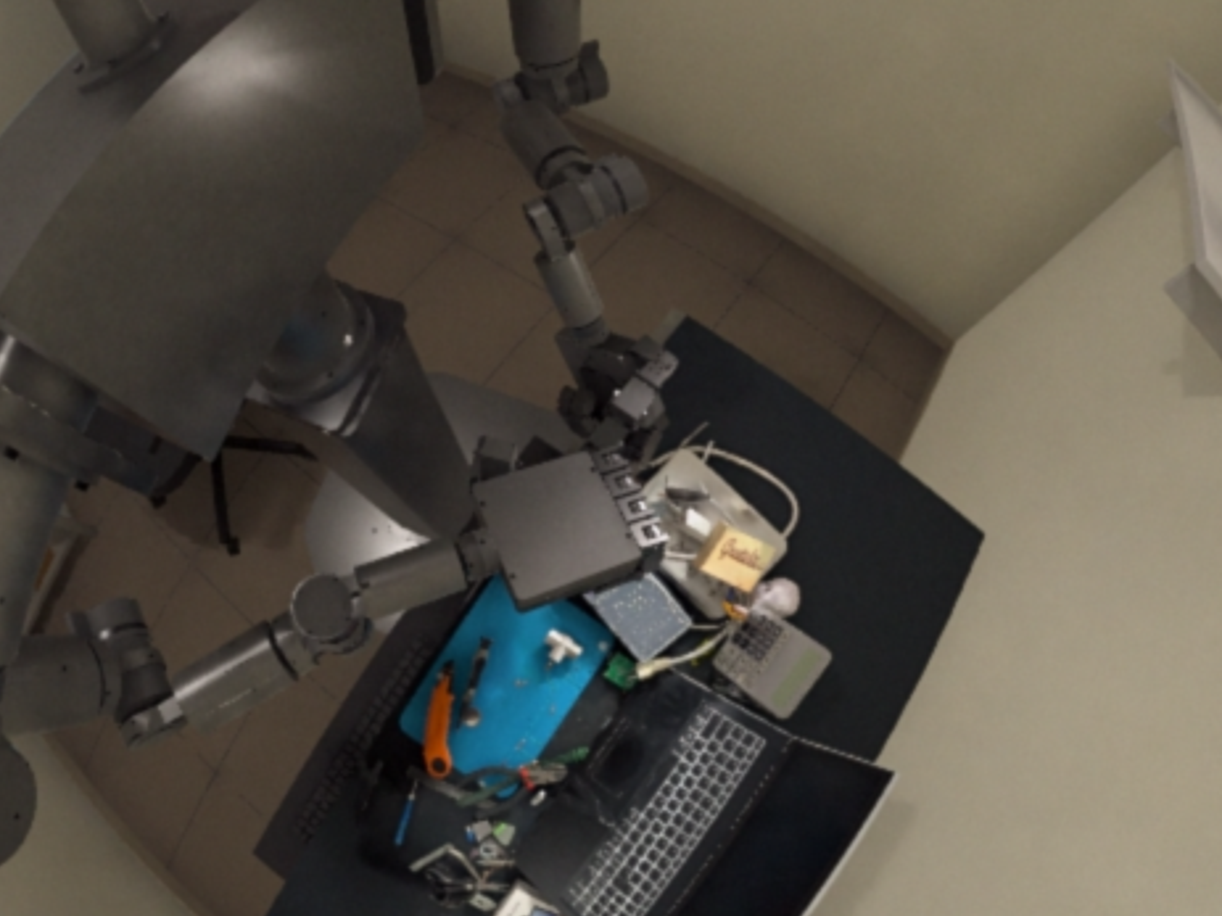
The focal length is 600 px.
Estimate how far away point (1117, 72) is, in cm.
76.4
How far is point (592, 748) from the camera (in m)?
0.802
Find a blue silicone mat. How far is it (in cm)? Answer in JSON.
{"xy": [497, 685], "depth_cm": 81.3}
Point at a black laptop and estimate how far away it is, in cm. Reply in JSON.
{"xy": [706, 809], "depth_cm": 69.0}
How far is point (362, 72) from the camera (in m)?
0.287
